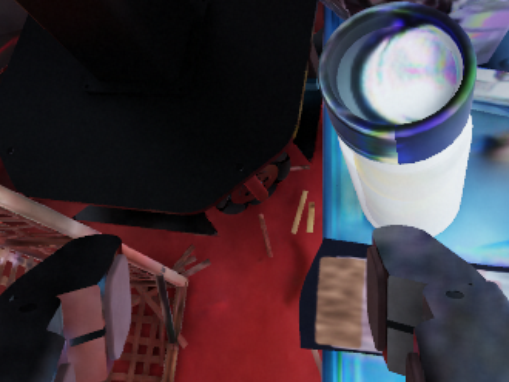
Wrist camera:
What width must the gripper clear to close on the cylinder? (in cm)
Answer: 7.4
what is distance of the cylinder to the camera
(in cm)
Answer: 28.4
